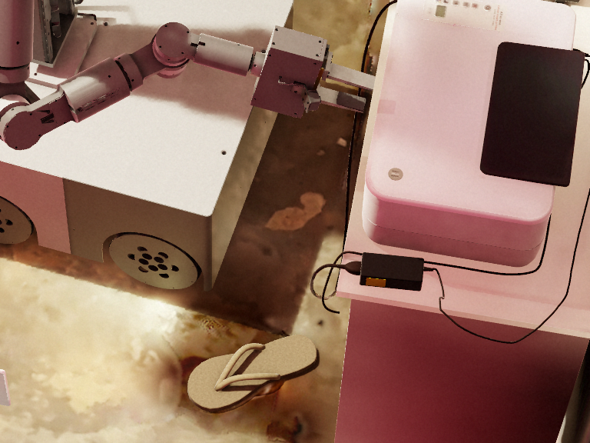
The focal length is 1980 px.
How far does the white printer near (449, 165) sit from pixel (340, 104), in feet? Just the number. 0.7
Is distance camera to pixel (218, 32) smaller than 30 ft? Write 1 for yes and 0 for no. 1
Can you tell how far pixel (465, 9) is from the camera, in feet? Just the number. 10.4
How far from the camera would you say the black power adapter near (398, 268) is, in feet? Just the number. 10.0
